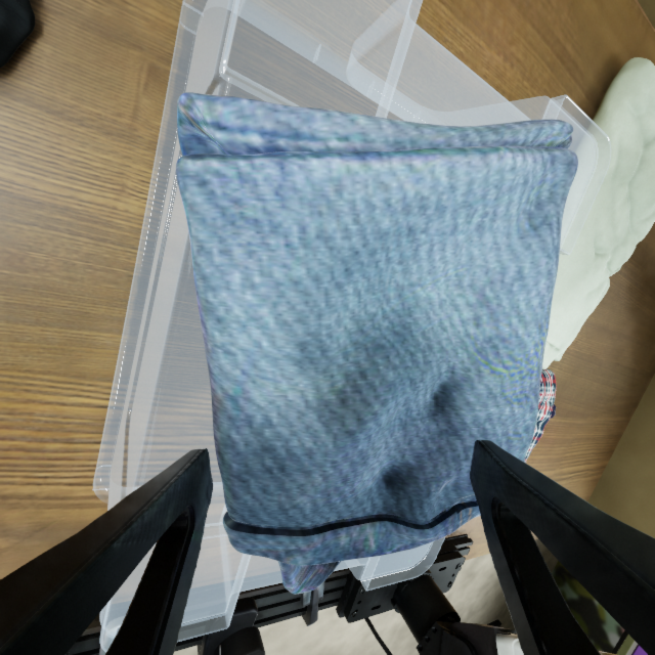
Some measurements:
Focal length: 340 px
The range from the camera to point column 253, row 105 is 10 cm.
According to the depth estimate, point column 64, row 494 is 27 cm from the camera.
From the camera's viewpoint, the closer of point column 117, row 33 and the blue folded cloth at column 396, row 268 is the blue folded cloth at column 396, row 268.
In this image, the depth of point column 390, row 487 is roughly 18 cm.
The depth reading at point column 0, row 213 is 20 cm.
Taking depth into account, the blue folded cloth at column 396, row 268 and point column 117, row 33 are 23 cm apart.
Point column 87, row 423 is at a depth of 26 cm.
